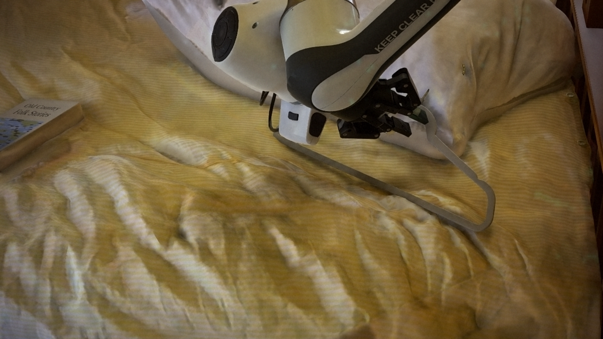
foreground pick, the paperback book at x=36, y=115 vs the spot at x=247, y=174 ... The spot at x=247, y=174.
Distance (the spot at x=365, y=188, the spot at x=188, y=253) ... 0.28 m.
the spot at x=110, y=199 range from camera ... 1.45 m.
